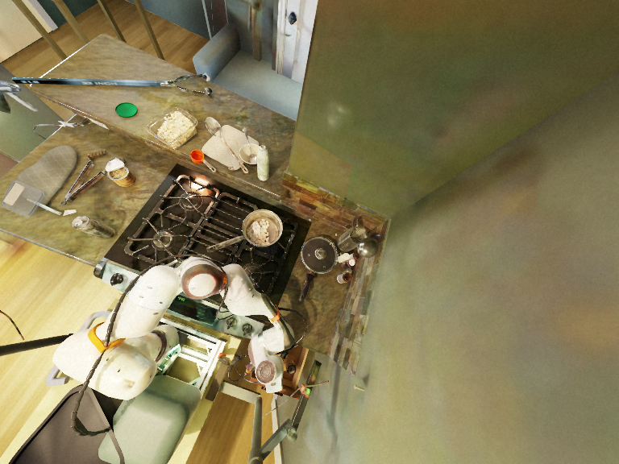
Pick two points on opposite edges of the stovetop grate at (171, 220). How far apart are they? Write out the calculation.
True span ≈ 23.0 cm
Edge pixels: (154, 207), (192, 236)
Apparent span = √((192 - 154)² + (236 - 207)²) = 48 px
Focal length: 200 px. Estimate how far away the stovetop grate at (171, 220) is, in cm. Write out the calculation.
Distance = focal length · true span / apparent span = 200 · 23.0 / 48 = 95.8 cm
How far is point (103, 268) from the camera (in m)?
0.885
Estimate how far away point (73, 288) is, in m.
1.570
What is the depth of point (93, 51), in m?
1.020
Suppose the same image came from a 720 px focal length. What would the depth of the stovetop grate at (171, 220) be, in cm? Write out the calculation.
Distance = focal length · true span / apparent span = 720 · 23.0 / 48 = 345.0 cm
